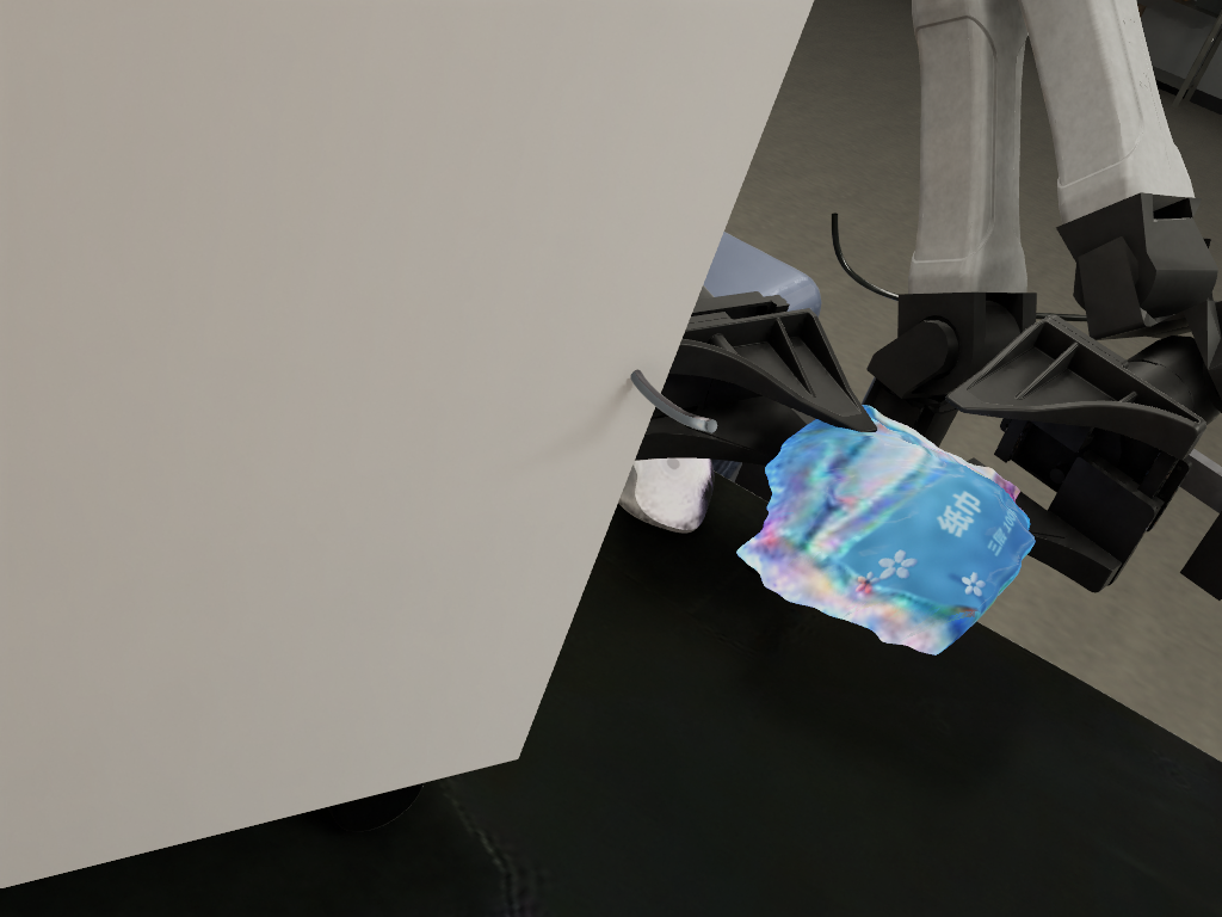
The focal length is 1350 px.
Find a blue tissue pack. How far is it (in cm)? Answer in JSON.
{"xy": [905, 502], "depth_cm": 66.3}
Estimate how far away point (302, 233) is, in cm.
34.0
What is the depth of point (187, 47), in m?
0.30
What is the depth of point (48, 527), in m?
0.35
